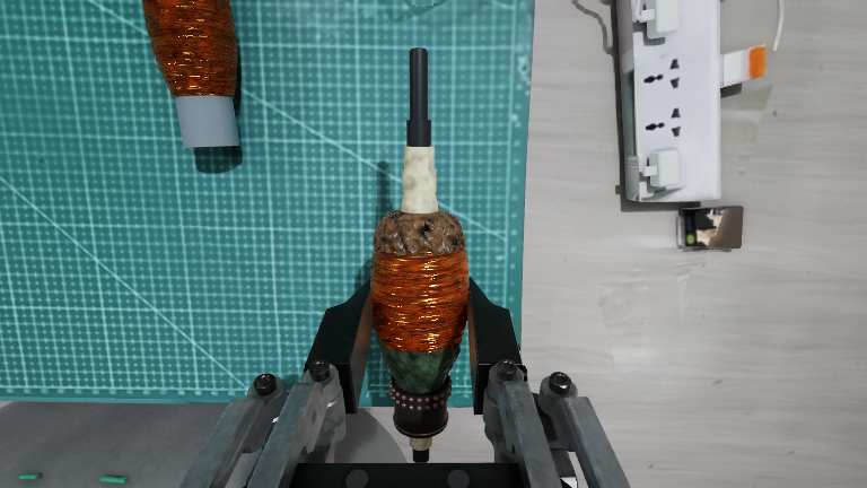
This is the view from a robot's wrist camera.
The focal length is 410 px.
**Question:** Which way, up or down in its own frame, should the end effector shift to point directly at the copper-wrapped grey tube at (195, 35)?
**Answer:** In the gripper's frame, the vertical direction toward the copper-wrapped grey tube at (195, 35) is up.

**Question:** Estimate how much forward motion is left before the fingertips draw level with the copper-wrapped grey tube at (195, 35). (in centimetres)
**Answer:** The copper-wrapped grey tube at (195, 35) is 5.5 centimetres ahead.

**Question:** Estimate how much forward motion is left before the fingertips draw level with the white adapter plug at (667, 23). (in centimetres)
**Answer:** The white adapter plug at (667, 23) is 34.4 centimetres ahead.

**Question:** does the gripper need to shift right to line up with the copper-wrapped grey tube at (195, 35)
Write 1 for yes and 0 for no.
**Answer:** 0

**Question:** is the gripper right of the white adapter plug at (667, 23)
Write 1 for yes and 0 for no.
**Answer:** 0

